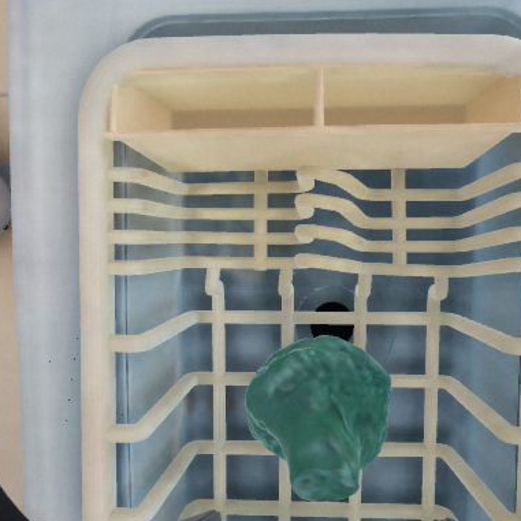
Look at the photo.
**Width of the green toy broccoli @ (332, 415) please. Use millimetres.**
My estimate is 48 millimetres.

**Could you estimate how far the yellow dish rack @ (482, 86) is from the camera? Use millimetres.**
Close to 169 millimetres.

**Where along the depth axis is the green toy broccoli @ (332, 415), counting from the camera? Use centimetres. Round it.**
It's about 17 centimetres away.

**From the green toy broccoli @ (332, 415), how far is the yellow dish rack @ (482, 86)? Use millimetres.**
Roughly 107 millimetres.

